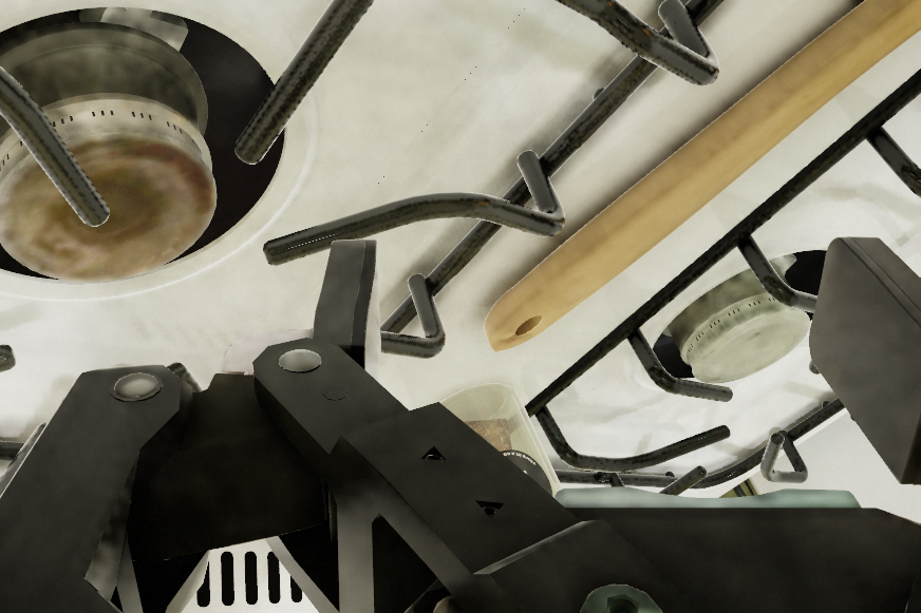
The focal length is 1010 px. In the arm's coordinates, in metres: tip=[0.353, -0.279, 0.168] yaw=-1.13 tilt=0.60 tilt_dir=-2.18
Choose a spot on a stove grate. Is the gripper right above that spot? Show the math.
Stove grate: pixel (690, 53)
Spot straight below the gripper: above the image
Offset right in the image ≈ 0.063 m
Offset up in the image ≈ -0.030 m
Image right, in the arm's axes = (cos(yaw), sin(yaw)) = (cos(-1.13), sin(-1.13)) = (0.427, -0.904)
Image up, in the arm's axes = (-sin(yaw), cos(yaw)) = (0.904, 0.427)
Move = offset right × image right + offset up × image up = 0.063 × (0.427, -0.904) + (-0.030) × (0.904, 0.427) = (0.000, -0.070) m
New position = tip + move = (0.353, -0.279) + (0.000, -0.070) = (0.353, -0.349) m
Length of the move = √(0.000² + (-0.070)²) = 0.070 m
Lined up (within 0.02 m)? 0.070 ≥ 0.02, so no
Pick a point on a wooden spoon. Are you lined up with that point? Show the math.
Wooden spoon: pixel (668, 211)
Spot straight below the gripper: above the image
Offset right in the image ≈ 0.082 m
Offset up in the image ≈ -0.110 m
Image right, in the arm's axes = (cos(yaw), sin(yaw)) = (cos(-1.13), sin(-1.13)) = (0.427, -0.904)
Image up, in the arm's axes = (-sin(yaw), cos(yaw)) = (0.904, 0.427)
Move = offset right × image right + offset up × image up = 0.082 × (0.427, -0.904) + (-0.110) × (0.904, 0.427) = (-0.064, -0.121) m
New position = tip + move = (0.353, -0.279) + (-0.064, -0.121) = (0.289, -0.400) m
Length of the move = √((-0.064)² + (-0.121)²) = 0.137 m
Lined up (within 0.02 m)? 0.137 ≥ 0.02, so no
